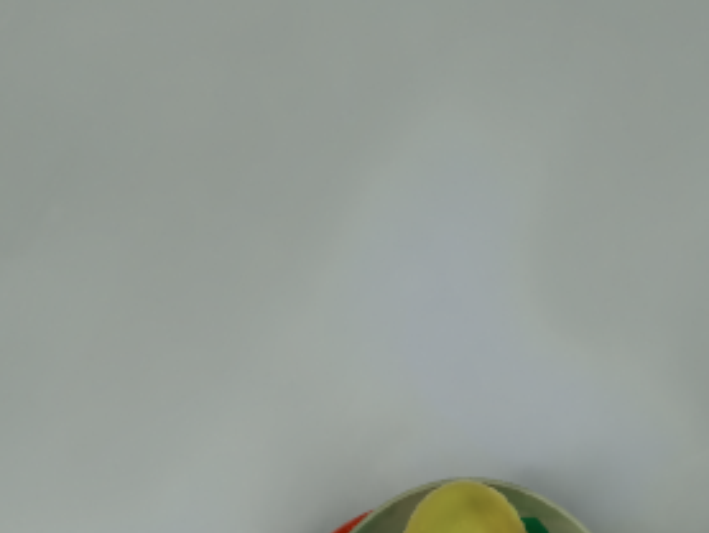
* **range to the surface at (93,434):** 0.232 m
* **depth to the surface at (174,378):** 0.233 m
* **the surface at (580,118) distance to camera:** 0.234 m
